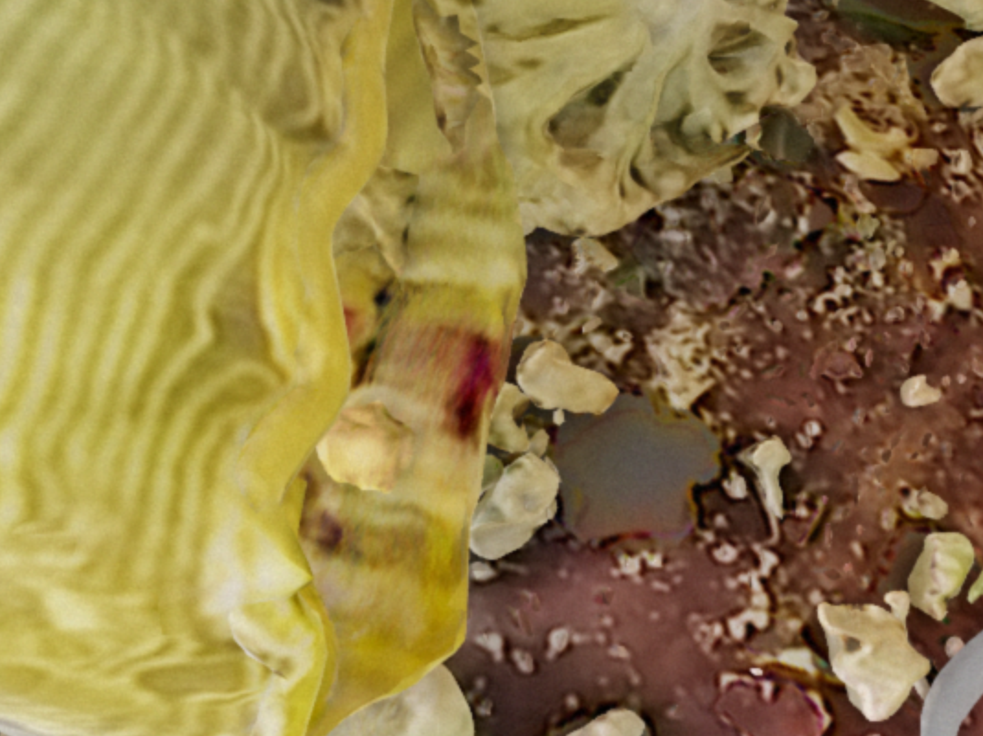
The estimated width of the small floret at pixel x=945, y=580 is 1.9 centimeters.
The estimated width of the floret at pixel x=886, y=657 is 2.9 centimeters.
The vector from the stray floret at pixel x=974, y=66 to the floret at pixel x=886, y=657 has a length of 27.5 centimeters.
